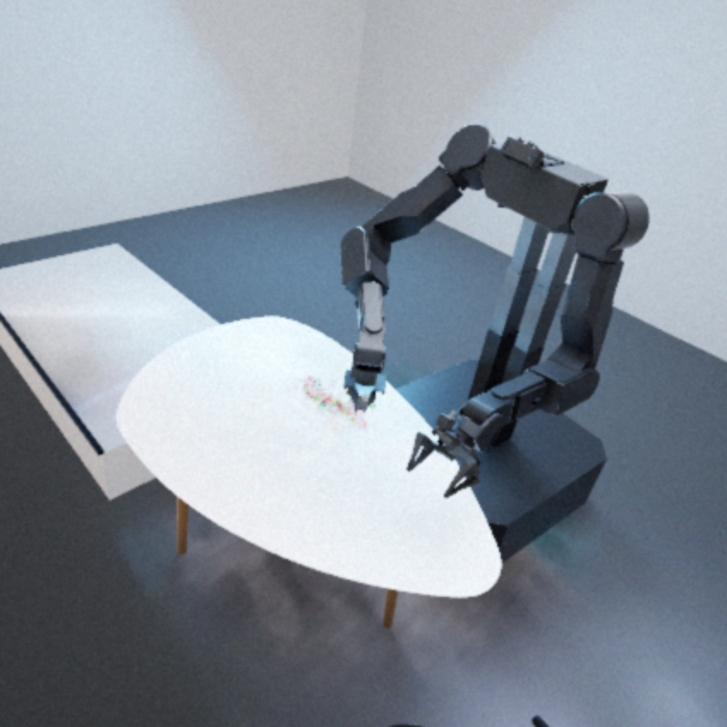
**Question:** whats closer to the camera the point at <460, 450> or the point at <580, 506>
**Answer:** The point at <460, 450>.

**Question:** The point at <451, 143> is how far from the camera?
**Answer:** 4.9 feet.

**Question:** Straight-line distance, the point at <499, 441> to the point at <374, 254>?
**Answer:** 2.3 feet.

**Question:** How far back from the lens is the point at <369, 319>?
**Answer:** 4.7 feet.

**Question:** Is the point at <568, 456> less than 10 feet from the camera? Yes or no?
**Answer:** Yes.

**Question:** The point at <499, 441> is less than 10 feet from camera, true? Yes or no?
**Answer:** Yes.

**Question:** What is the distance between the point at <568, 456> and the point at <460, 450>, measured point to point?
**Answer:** 2.7 feet.

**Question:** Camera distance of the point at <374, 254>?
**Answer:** 5.1 feet.

